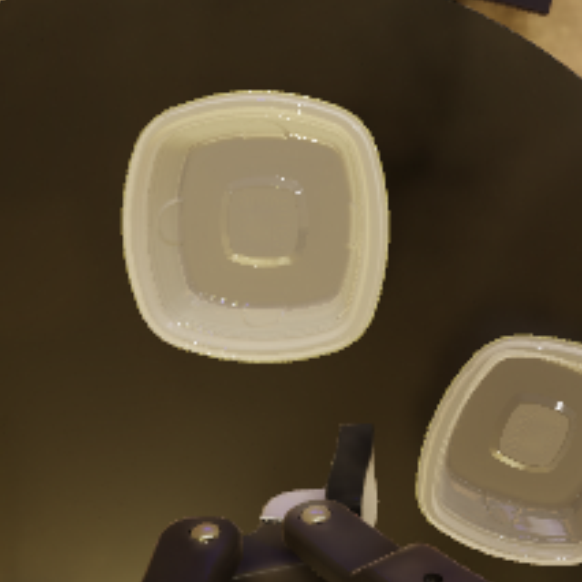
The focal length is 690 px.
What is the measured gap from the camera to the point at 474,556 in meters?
0.539

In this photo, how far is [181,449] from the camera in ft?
1.818

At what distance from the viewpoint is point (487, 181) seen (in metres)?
0.475

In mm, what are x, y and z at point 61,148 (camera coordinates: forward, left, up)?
(516, 181, 110)

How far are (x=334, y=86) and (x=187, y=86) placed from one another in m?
0.108

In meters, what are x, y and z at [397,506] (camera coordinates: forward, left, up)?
(0.538, -0.084, -0.176)

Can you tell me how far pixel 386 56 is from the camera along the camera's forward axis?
1.535ft

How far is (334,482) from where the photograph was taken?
128 millimetres

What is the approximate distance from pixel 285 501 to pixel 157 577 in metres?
0.035

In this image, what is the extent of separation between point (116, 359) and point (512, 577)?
38.2cm

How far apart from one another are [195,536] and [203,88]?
0.429m

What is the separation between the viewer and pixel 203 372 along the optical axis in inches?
21.14

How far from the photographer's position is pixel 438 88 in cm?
46.7

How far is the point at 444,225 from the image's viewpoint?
19.16 inches
